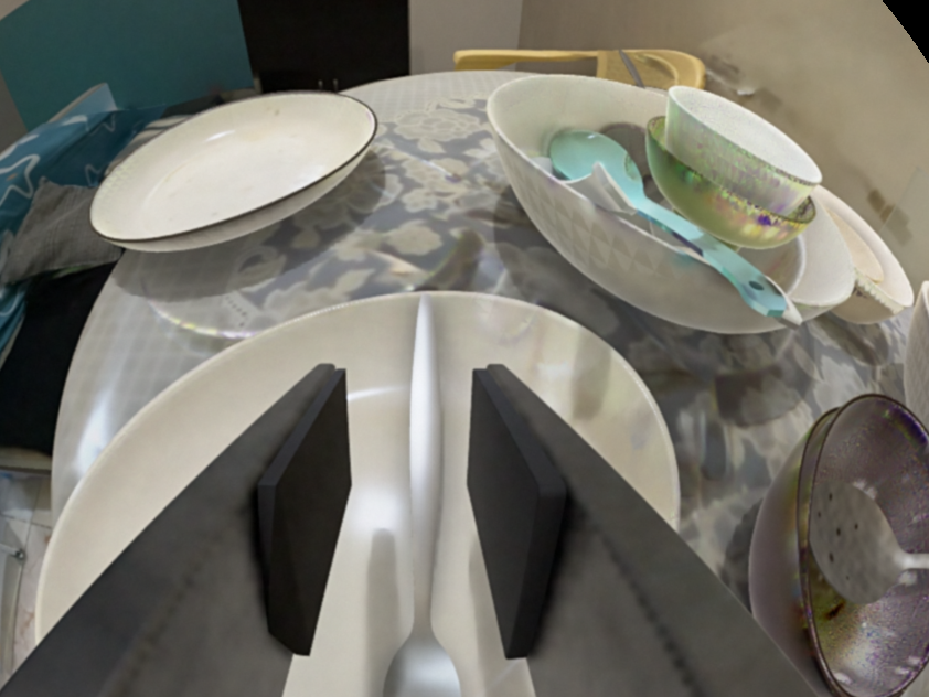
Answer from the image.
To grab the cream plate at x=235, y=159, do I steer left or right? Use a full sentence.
Relative to the gripper, the cream plate at x=235, y=159 is on the left.

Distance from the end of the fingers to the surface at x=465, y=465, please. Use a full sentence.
The surface at x=465, y=465 is located 6.5 cm from the end effector's fingertips.

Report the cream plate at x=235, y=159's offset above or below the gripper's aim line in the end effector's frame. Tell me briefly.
The gripper should go 12.5 cm up.

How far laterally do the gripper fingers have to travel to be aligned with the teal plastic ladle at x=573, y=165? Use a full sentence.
The lateral offset of the teal plastic ladle at x=573, y=165 from the gripper fingertips is 10.5 cm to the right.

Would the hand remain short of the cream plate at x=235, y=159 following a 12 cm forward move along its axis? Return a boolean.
true

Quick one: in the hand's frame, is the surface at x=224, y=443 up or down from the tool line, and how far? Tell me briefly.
Move 3.0 cm down.

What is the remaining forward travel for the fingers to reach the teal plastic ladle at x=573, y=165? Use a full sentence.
For the fingertips to be even with the teal plastic ladle at x=573, y=165, the arm must advance 18.0 cm.

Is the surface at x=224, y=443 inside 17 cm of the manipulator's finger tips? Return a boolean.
true

